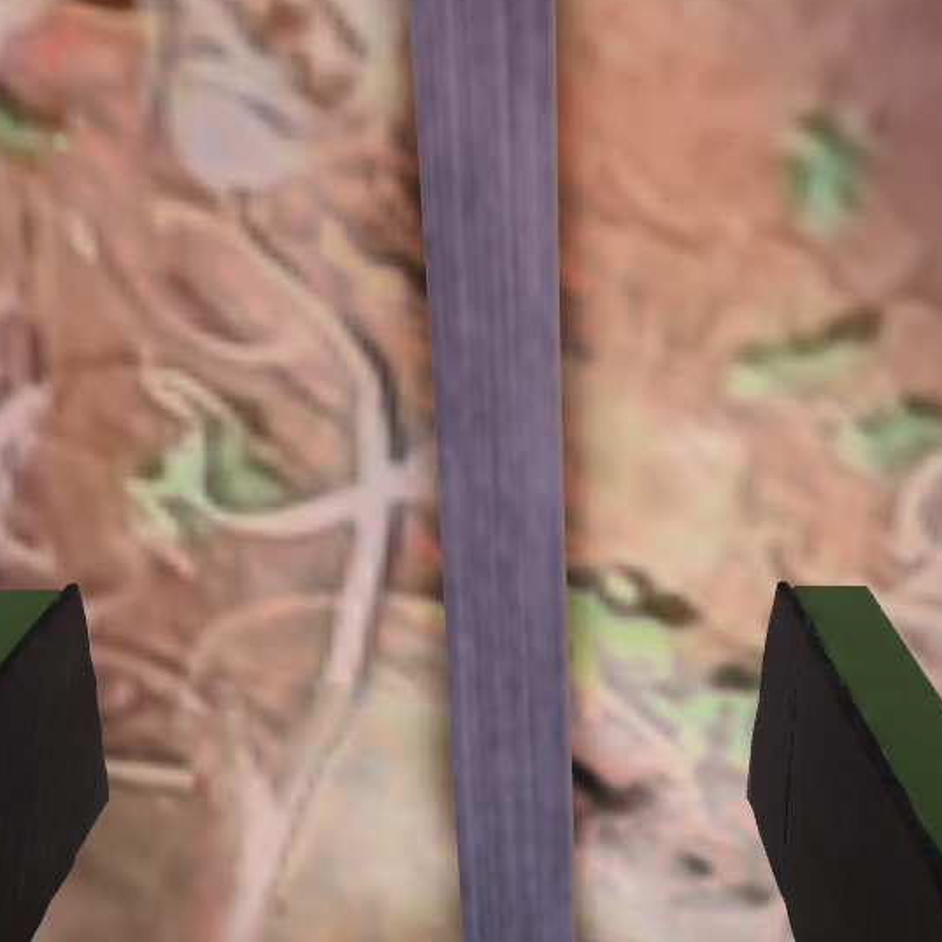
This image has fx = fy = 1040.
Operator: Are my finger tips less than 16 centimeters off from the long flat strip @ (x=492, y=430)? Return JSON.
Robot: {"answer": true}
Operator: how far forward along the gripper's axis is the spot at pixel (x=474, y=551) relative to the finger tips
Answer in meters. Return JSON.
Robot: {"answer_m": 0.104}
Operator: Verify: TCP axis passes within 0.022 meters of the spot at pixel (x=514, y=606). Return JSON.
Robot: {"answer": false}
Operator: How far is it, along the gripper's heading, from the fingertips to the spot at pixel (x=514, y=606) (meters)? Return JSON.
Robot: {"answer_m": 0.104}
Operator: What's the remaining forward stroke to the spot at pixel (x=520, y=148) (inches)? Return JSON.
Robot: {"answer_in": 4.0}
